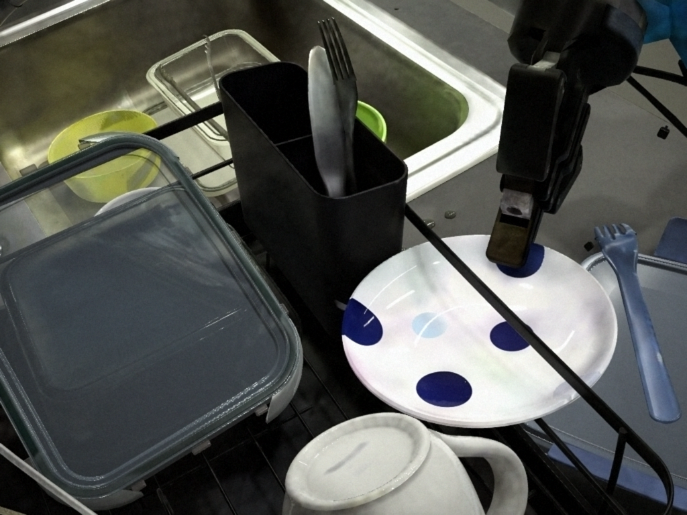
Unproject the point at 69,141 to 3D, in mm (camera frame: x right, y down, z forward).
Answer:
(-301, -127, 1029)

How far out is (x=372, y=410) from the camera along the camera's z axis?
562mm

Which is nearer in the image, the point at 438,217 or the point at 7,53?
the point at 438,217

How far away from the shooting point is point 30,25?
103.6cm

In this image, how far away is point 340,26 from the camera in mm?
962

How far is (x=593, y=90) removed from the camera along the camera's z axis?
0.568 metres

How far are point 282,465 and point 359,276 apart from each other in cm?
12.1

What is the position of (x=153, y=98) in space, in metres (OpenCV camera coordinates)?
(-0.228, -0.190, 1.124)

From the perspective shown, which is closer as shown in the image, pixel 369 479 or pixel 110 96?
pixel 369 479

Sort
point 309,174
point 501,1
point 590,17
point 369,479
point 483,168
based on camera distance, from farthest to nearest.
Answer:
point 483,168 → point 501,1 → point 309,174 → point 590,17 → point 369,479

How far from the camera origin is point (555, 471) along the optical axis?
475 mm

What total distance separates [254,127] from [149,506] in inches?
8.90

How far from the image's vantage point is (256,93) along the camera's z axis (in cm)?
60.5

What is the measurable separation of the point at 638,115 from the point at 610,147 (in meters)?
0.046

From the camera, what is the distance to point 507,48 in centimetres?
85.0

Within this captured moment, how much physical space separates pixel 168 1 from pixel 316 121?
2.010 ft

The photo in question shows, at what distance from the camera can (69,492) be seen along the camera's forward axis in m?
0.464
